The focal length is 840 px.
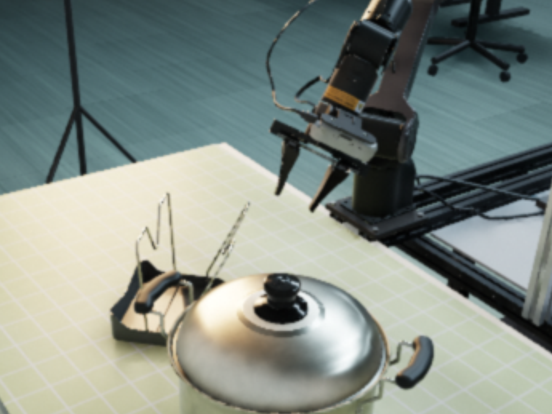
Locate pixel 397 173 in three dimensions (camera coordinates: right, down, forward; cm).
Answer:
(18.5, -5.1, 128.0)

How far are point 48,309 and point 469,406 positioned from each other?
55.1 cm

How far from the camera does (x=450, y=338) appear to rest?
1069 millimetres

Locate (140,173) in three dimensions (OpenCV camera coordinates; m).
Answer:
(-0.237, -0.058, 1.471)

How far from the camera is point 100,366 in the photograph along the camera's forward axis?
993 mm

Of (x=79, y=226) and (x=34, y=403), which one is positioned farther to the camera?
(x=79, y=226)

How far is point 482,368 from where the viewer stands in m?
1.01

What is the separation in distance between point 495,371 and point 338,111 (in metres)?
0.39

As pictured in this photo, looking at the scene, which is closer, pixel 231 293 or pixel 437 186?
pixel 231 293

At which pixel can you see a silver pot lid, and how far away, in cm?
(290, 346), 77.3 cm

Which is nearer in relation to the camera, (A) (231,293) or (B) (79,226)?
(A) (231,293)

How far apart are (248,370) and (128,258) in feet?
1.66

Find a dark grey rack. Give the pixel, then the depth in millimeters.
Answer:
[120, 315], 1071 millimeters

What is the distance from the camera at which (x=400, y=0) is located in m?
1.15

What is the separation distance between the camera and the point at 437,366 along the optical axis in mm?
1015

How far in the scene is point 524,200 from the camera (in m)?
1.47

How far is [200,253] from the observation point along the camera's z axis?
48.69 inches

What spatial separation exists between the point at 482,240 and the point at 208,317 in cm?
65.5

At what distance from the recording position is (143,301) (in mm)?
849
